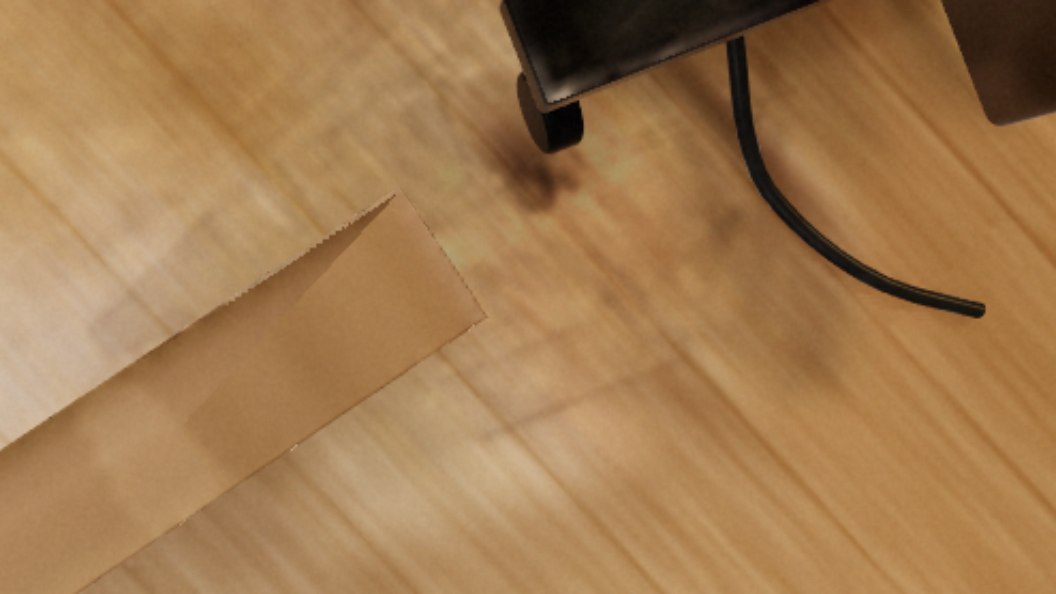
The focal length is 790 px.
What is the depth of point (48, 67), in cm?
58.1
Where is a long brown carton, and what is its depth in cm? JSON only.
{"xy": [392, 308], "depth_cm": 44.4}
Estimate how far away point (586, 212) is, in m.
0.598
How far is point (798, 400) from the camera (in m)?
0.603
